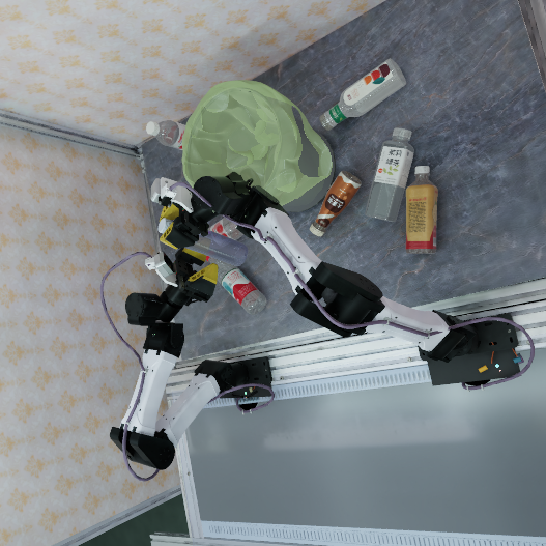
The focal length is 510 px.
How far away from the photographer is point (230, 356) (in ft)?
4.825

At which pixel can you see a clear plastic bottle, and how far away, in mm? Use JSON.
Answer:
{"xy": [174, 140], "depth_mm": 1340}

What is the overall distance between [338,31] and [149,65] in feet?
1.540

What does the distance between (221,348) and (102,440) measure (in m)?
0.403

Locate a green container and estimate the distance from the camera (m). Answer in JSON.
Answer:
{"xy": [262, 152], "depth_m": 1.275}

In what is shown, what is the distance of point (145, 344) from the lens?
45.59 inches

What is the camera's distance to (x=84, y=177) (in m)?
1.529

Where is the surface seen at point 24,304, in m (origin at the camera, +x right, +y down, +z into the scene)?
(-0.626, 0.079, 1.280)

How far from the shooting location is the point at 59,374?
131.4 centimetres

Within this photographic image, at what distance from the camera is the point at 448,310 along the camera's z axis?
1.139m

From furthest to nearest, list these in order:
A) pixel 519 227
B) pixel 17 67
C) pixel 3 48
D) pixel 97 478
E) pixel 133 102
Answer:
pixel 133 102 > pixel 97 478 > pixel 17 67 > pixel 3 48 > pixel 519 227

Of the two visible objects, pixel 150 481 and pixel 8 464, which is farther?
pixel 150 481

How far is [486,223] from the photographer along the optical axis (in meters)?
1.068

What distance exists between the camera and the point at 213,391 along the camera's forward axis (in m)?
1.268

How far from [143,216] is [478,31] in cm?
109.5

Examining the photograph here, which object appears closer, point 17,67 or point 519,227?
point 519,227

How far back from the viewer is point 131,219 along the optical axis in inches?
64.67

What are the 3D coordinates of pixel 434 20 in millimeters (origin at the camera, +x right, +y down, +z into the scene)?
(351, -549, 1129)

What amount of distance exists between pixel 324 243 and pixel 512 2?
63.1cm
